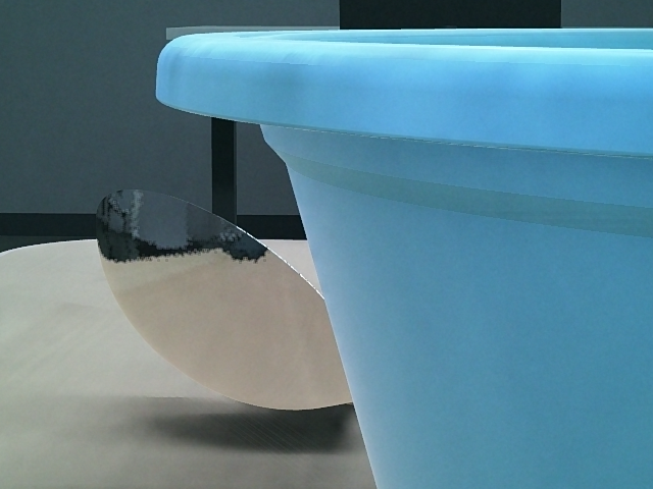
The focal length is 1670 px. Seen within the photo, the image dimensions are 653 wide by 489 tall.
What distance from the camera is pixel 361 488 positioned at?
33.6 cm

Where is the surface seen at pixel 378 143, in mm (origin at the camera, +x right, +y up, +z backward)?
(5, 10, -169)

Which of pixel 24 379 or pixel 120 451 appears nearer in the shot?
pixel 120 451

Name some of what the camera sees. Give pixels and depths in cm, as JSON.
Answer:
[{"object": "metal ladle", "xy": [191, 296], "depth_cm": 35.1}]

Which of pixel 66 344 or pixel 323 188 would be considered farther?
pixel 66 344

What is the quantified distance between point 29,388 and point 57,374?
1.8cm

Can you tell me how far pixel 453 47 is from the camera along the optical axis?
14.3cm

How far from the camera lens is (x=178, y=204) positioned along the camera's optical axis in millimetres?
348

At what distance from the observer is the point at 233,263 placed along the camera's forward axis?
0.34 meters

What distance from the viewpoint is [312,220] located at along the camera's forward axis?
204 millimetres

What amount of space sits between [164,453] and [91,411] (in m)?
0.04

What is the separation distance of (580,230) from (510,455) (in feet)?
0.11

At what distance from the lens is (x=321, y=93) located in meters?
0.15

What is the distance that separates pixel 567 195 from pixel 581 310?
13 millimetres

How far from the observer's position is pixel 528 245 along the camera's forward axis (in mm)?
157

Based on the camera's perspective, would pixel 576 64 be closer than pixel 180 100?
Yes

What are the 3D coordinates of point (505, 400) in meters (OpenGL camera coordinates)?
(0.018, -0.016, -0.170)

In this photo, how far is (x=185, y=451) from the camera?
0.36 metres
